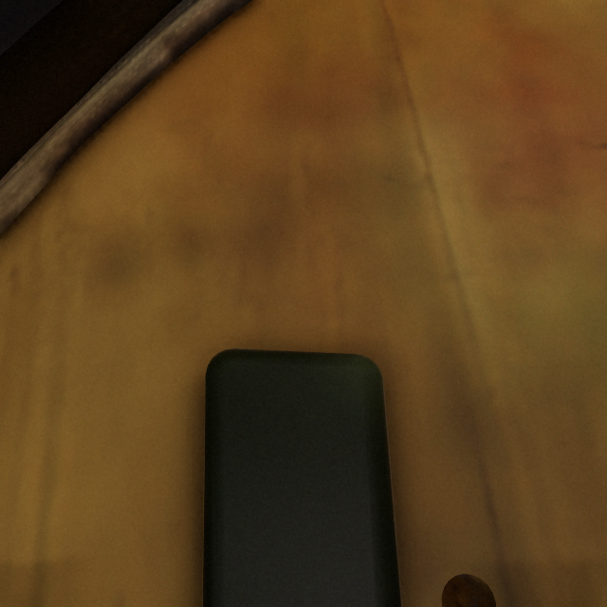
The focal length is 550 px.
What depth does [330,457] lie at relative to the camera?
87mm

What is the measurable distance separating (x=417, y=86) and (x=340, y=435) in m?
0.10

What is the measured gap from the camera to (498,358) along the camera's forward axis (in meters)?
0.11

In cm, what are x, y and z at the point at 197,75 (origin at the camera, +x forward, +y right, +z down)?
(15.0, -2.9, -6.2)

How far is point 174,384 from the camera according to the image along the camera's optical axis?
4.34 inches

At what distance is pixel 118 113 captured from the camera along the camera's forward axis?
14.4 cm

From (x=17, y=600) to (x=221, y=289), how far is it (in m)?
0.07

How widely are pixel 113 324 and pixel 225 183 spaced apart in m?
0.04

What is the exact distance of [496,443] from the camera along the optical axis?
104 millimetres

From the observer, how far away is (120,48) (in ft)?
0.44

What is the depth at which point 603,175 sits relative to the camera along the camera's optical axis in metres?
0.13

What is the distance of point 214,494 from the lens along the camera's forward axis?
0.280 feet

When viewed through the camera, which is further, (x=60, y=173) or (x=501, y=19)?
(x=501, y=19)

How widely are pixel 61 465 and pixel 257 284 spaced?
0.05 m

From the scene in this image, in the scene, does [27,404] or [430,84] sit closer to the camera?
[27,404]

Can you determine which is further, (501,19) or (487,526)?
(501,19)

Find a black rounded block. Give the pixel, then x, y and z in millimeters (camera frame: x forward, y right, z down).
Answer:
(302,499), at (85, 0, 30)

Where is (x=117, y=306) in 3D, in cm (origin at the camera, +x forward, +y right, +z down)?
(11.8, -4.0, 0.1)
